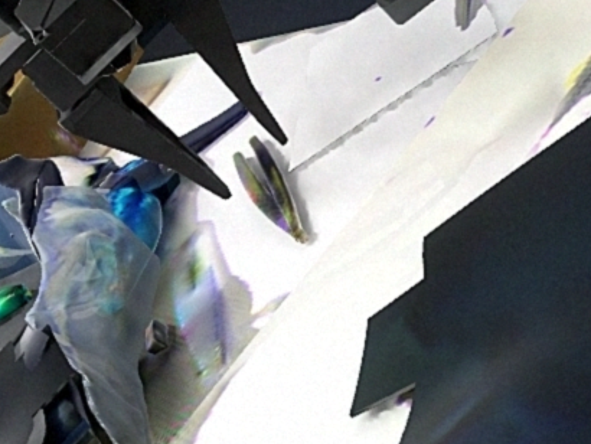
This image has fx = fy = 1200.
(1) Estimate how far from the lens the surface at (251, 299) is. I need it in centimeters.
Solution: approx. 45.3 cm
(2) How far do you reckon the surface at (508, 356) is from the surface at (440, 434), in centimeters?
Solution: approx. 2.8 cm
(3) What's the depth to the surface at (508, 356), in centimeters?
Solution: approx. 27.6 cm
(4) Estimate, in the real 3D scene, the distance from the surface at (352, 326) to the surface at (251, 299). I need it in centimeters.
Solution: approx. 10.1 cm
